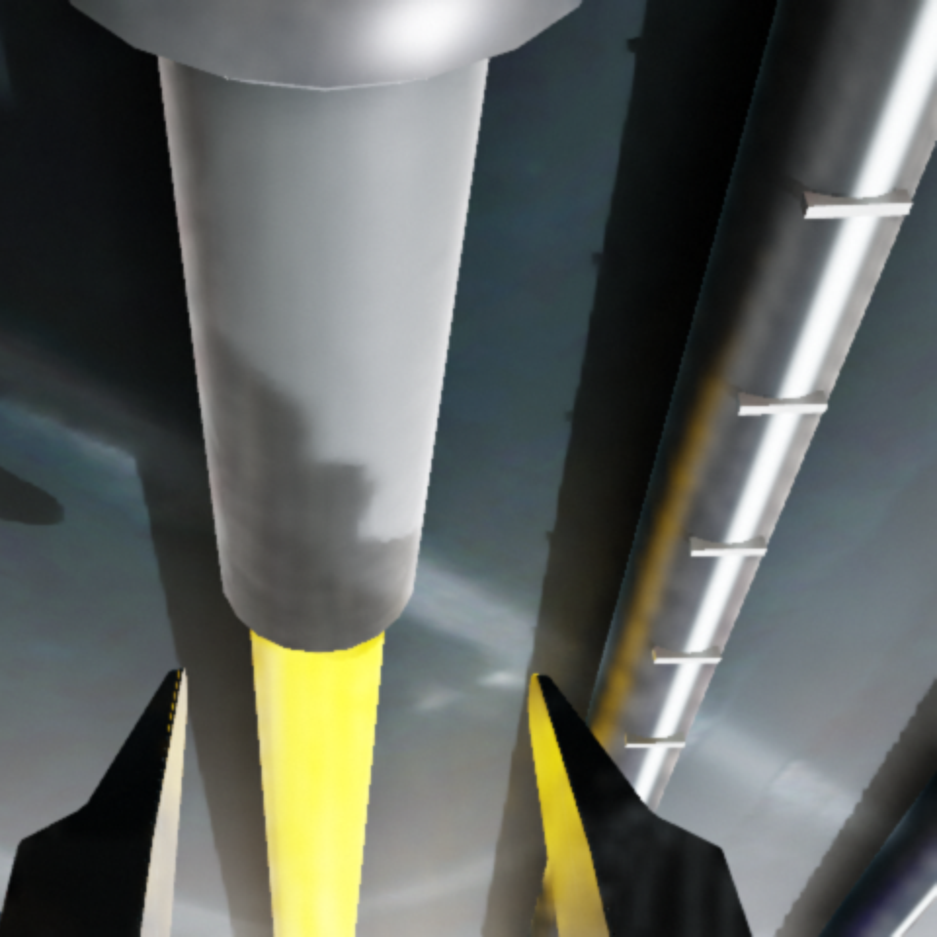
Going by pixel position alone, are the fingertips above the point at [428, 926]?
yes
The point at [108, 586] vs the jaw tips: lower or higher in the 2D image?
higher
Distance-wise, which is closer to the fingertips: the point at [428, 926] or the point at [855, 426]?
the point at [855, 426]
